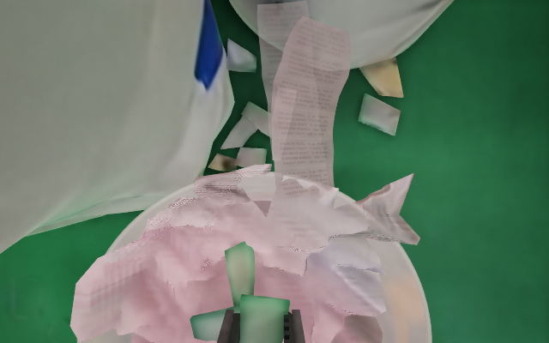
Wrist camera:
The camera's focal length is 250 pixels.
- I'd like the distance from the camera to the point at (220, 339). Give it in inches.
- That's 4 in.
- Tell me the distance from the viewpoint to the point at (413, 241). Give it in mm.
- The camera is 108 mm from the point at (413, 241).
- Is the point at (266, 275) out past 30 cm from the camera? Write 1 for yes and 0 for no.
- 0
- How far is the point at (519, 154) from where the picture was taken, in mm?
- Its depth is about 216 mm.
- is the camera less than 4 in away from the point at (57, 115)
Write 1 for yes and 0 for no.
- 1
